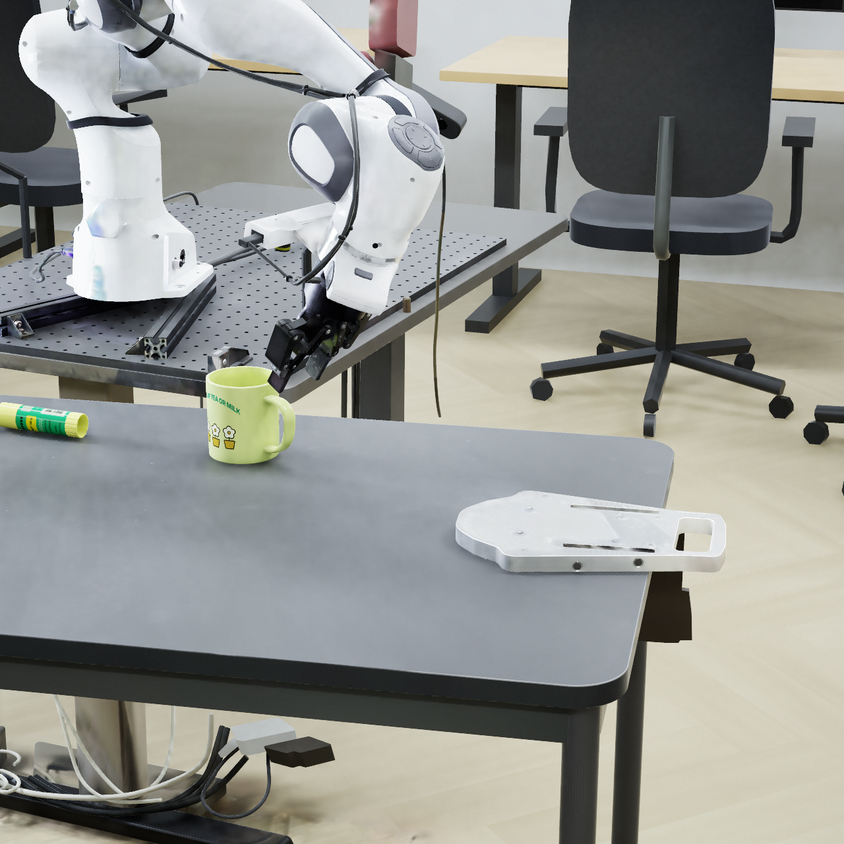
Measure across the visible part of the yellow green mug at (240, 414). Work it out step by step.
True span ≈ 10.8 cm
Endpoints: (207, 416), (294, 412)
Apparent span = √((294 - 207)² + (416 - 412)²) = 87 px
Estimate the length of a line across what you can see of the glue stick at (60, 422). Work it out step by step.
True span ≈ 8.9 cm
Endpoints: (15, 416), (88, 426)
Apparent span = √((88 - 15)² + (426 - 416)²) = 74 px
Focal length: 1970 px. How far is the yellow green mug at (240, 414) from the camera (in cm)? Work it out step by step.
Depth = focal length · true span / apparent span = 1970 · 10.8 / 87 = 244.6 cm
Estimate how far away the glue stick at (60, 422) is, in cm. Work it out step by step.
Depth = focal length · true span / apparent span = 1970 · 8.9 / 74 = 236.9 cm
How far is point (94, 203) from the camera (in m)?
2.68
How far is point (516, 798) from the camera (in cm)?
303.4
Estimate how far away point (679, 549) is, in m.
2.13
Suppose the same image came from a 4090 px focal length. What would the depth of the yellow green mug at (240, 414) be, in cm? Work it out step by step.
Depth = focal length · true span / apparent span = 4090 · 10.8 / 87 = 507.7 cm
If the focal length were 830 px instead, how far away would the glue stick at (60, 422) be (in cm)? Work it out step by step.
Depth = focal length · true span / apparent span = 830 · 8.9 / 74 = 99.8 cm
